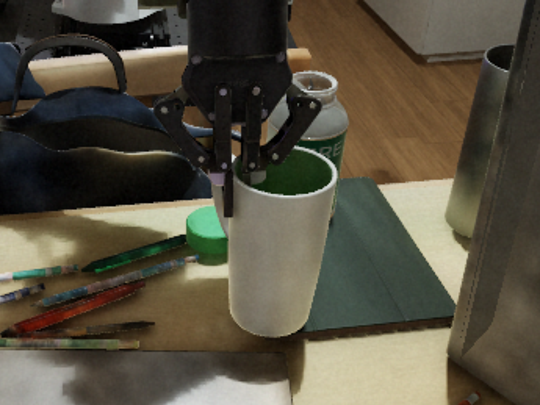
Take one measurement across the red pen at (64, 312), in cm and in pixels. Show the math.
Physical size ≈ 15.4 cm
Opposite edges: (0, 336), (145, 283)
Size in pixels = √((145 − 0)² + (336 − 283)²) = 154 px
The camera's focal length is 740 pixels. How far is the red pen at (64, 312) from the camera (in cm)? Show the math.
Distance from the camera = focal length × physical size ÷ size in pixels = 740 × 15.4 ÷ 154 = 74.0 cm
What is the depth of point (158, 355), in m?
0.651
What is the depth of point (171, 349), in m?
0.689
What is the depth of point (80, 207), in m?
0.901
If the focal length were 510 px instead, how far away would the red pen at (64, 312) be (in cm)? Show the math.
Distance from the camera = focal length × physical size ÷ size in pixels = 510 × 15.4 ÷ 154 = 51.0 cm
